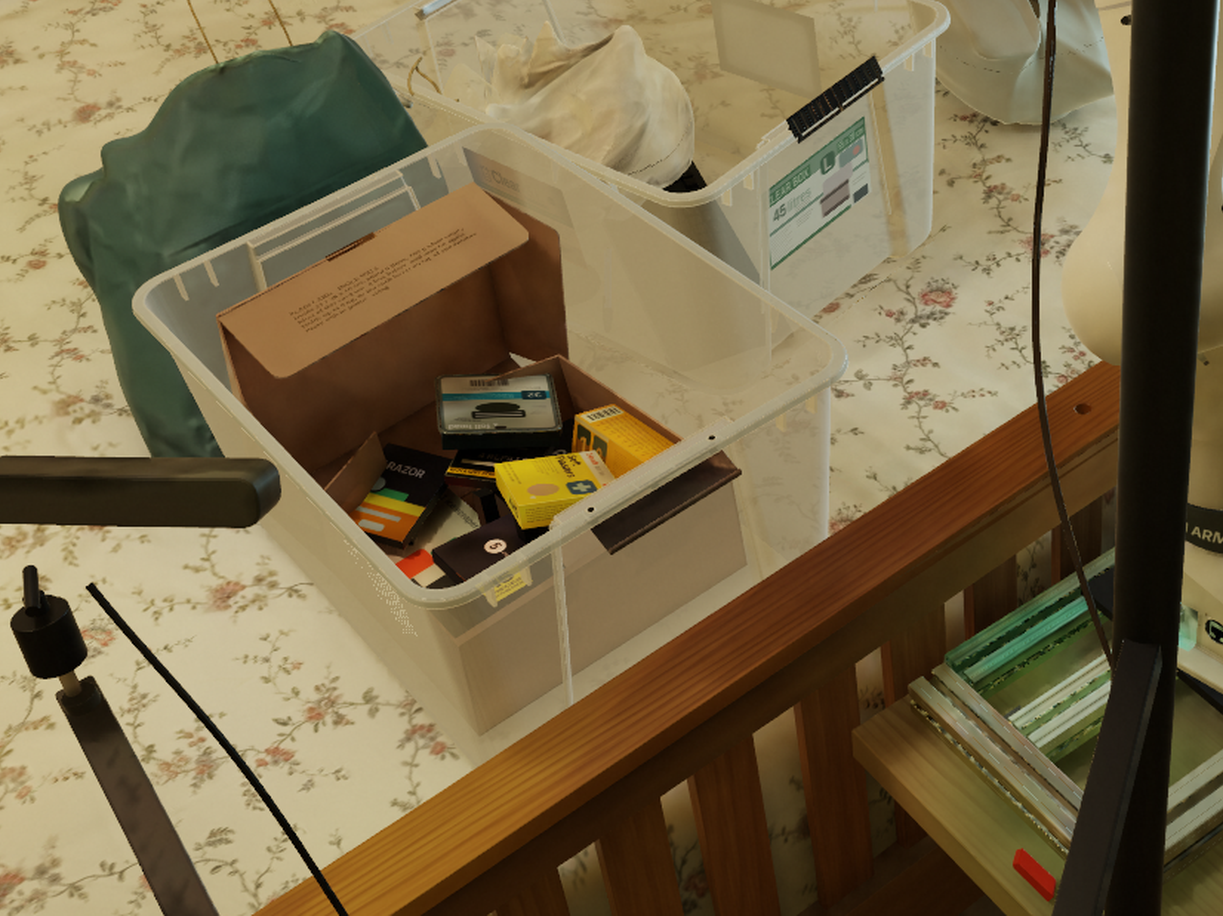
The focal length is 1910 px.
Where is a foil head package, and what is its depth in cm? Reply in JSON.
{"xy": [495, 412], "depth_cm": 170.2}
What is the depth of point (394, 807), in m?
1.502
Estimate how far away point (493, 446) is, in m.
1.679
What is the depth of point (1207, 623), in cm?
147.6
